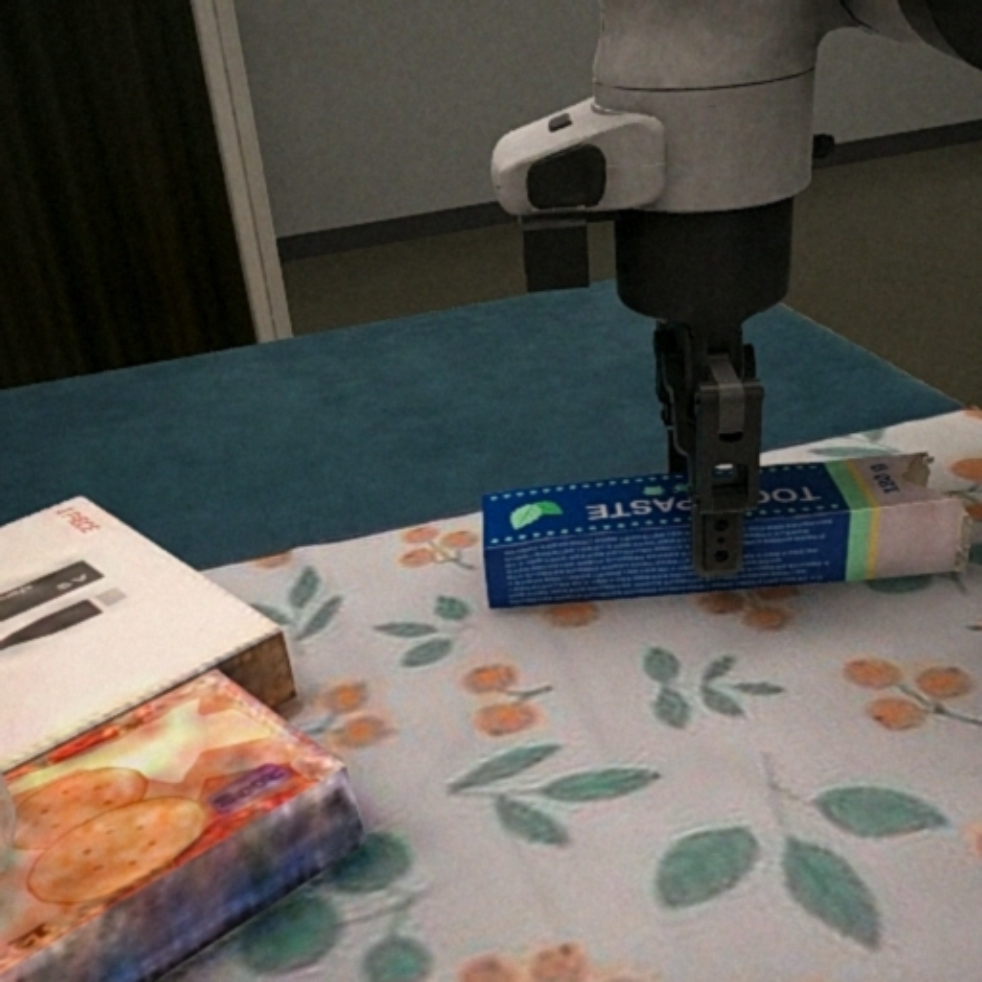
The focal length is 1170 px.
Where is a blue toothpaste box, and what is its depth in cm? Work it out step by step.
Location: (620, 545)
Edge pixels: (483, 548), (964, 510)
Size in the image = √((964 − 483)² + (548 − 510)²) = 482 px
True size ≈ 21.9 cm
Depth = focal length × true size / size in the image = 1170 × 21.9 / 482 = 53.2 cm
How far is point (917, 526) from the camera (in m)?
0.534
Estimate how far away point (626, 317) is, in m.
0.913
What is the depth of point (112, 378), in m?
0.897
